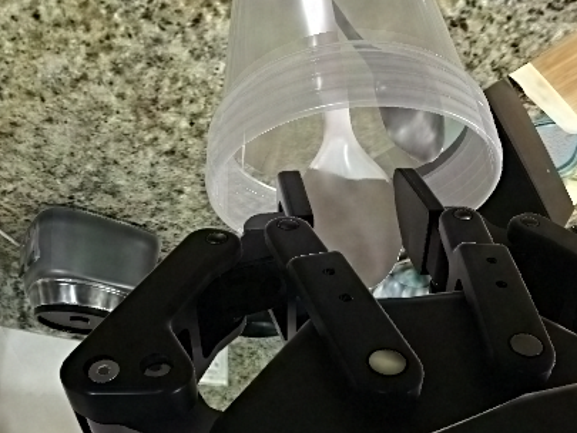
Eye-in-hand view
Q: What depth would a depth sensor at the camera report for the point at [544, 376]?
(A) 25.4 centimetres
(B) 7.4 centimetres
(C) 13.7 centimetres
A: (B)
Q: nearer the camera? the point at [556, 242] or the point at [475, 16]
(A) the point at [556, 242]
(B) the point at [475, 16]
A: (A)
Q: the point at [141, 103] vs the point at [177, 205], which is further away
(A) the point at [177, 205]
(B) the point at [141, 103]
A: (A)
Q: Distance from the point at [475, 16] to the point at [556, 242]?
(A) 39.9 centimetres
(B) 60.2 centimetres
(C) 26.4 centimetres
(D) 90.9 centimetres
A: (C)
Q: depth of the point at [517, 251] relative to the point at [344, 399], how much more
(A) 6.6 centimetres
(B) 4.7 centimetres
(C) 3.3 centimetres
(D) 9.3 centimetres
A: (B)
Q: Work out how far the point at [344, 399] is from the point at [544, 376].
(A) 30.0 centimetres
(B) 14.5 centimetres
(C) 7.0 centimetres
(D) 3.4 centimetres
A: (D)
